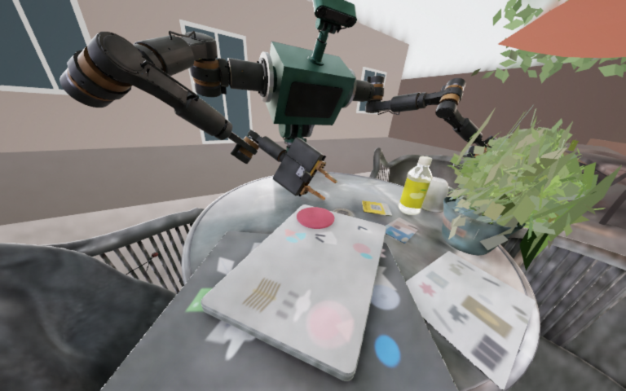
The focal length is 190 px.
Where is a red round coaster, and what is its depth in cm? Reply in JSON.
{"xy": [324, 217], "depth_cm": 43.2}
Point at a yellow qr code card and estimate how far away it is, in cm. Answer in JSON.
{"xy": [375, 209], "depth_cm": 58.9}
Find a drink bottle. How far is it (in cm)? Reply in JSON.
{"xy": [416, 182], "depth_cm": 52.7}
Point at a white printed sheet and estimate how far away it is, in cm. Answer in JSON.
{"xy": [473, 296], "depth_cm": 32.5}
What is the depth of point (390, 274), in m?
0.33
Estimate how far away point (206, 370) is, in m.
0.20
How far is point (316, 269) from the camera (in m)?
0.30
